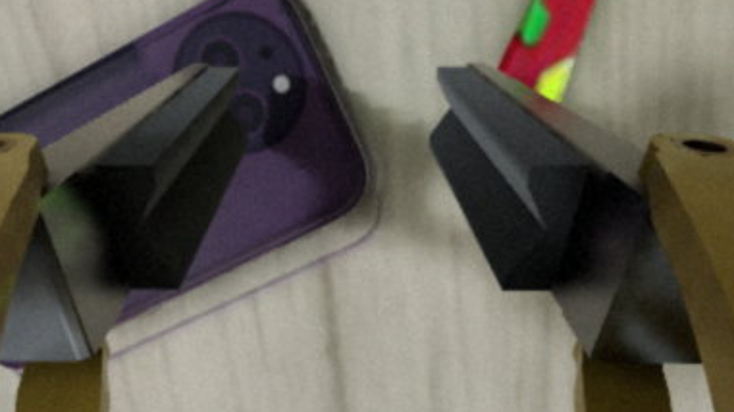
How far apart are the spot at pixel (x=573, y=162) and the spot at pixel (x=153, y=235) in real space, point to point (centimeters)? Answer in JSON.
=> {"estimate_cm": 5.9}
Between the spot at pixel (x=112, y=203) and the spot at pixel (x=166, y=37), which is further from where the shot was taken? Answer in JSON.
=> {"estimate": "spot at pixel (x=166, y=37)"}
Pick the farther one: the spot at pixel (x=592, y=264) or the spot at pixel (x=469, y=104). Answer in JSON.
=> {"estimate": "spot at pixel (x=469, y=104)"}
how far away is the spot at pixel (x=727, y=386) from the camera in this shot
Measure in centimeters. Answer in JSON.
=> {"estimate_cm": 2.5}
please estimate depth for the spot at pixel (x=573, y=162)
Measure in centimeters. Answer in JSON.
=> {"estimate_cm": 6.5}
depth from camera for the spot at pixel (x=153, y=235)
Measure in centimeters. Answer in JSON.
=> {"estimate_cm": 6.7}
